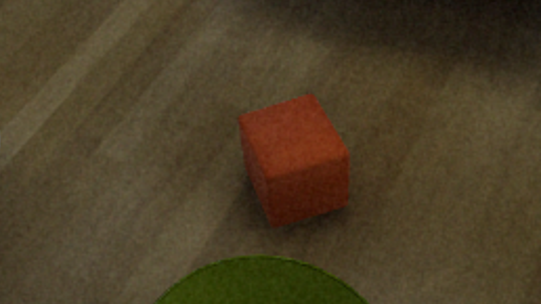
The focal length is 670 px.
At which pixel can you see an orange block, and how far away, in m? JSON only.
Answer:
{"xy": [288, 133], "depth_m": 0.397}

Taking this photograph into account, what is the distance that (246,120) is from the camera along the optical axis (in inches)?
15.94

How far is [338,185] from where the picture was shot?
1.321 ft

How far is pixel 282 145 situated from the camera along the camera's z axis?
39.1cm

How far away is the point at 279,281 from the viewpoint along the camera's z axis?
0.34 meters

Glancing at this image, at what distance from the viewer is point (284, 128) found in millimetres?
399

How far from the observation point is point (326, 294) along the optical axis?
1.099 feet
